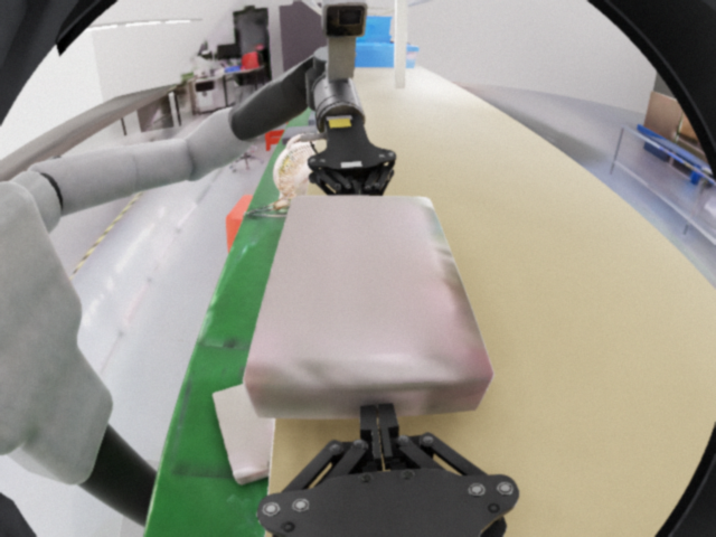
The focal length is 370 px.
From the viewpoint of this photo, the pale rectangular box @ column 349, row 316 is 19.5 cm away.
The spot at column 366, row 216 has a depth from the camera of 28.4 cm.
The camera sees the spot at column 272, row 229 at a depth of 116.2 cm.
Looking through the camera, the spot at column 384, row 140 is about 63.0 cm away.
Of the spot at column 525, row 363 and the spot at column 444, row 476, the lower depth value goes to the spot at column 444, row 476.
